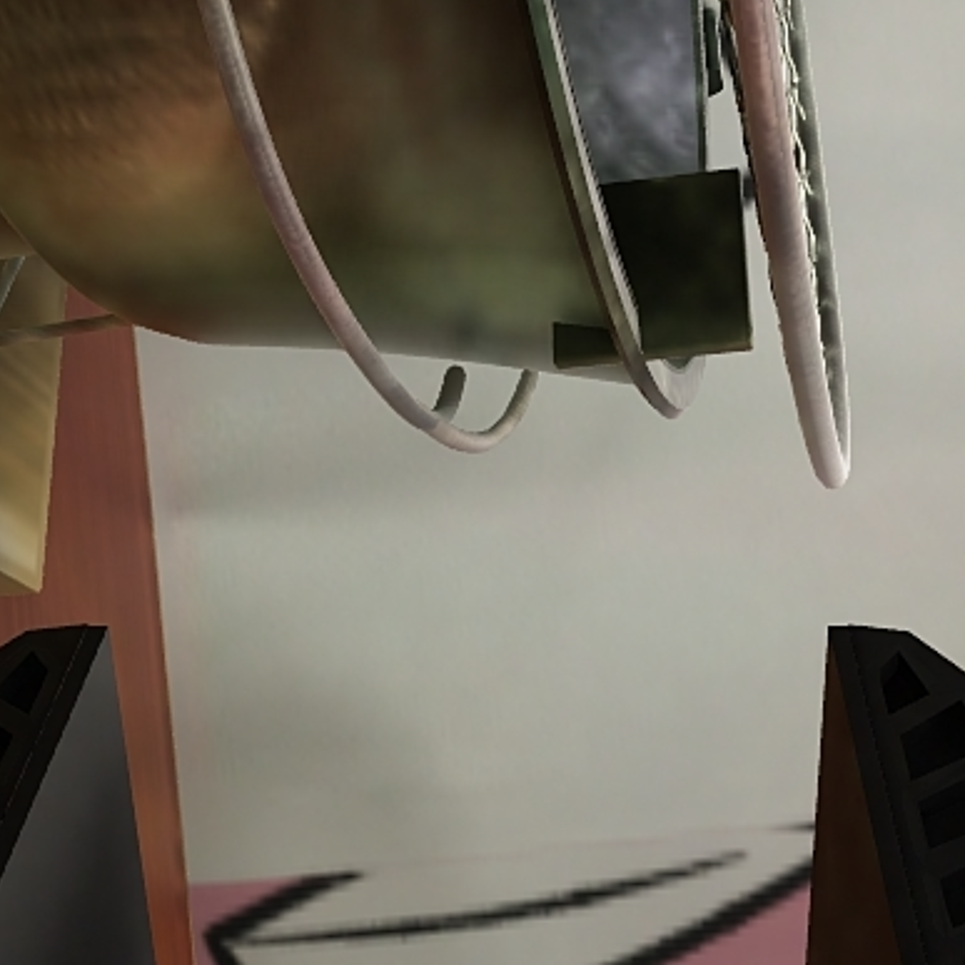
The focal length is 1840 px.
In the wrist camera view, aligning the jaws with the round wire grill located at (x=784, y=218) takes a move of 2.6 centimeters to the right and 0.2 centimeters up.
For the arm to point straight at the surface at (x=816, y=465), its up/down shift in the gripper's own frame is 4.4 centimeters down.
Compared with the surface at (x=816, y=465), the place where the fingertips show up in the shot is lower.
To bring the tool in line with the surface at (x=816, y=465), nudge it right.
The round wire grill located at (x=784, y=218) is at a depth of 18.5 centimeters.
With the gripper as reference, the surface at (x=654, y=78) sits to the right.
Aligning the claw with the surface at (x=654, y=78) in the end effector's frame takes 1.9 centimeters to the right and 4.1 centimeters down.
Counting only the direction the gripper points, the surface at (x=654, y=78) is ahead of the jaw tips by 27.1 centimeters.
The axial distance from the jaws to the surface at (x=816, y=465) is 12.0 centimeters.
